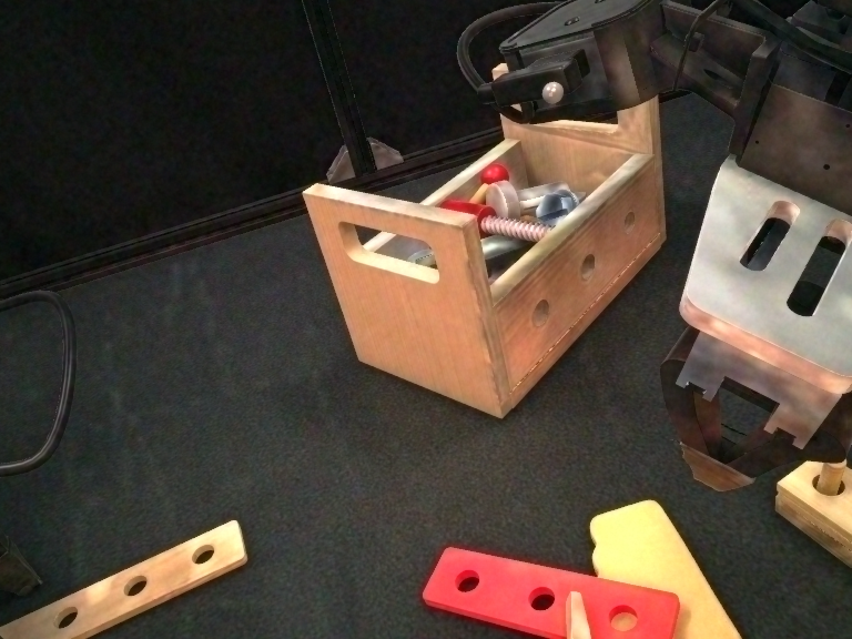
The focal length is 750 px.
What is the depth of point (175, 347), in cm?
57.4
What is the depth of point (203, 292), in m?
0.636
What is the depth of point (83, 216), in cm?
69.4
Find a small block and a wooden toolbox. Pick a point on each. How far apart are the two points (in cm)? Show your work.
Small block: at (833, 548), depth ≈ 31.9 cm
Wooden toolbox: at (523, 308), depth ≈ 41.8 cm
Offset in the image plane ≈ 15.8 cm
Depth offset = 41.8 − 31.9 = 9.9 cm
Straight-line distance = √(offset in the image plane² + depth offset²) = √(15.8² + 9.9²) = 18.6 cm
